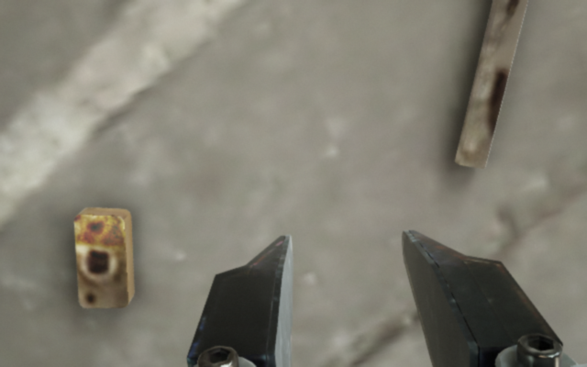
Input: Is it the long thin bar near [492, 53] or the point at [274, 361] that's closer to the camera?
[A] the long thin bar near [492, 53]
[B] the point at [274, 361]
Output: [B] the point at [274, 361]
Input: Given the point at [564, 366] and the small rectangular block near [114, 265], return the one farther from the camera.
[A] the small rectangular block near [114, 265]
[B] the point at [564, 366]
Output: [A] the small rectangular block near [114, 265]
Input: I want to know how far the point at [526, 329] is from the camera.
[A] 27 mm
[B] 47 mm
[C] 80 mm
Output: [C] 80 mm
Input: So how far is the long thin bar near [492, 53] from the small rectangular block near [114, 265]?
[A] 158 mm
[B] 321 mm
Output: [A] 158 mm
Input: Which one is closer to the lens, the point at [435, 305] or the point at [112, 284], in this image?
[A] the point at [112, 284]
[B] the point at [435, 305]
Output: [B] the point at [435, 305]
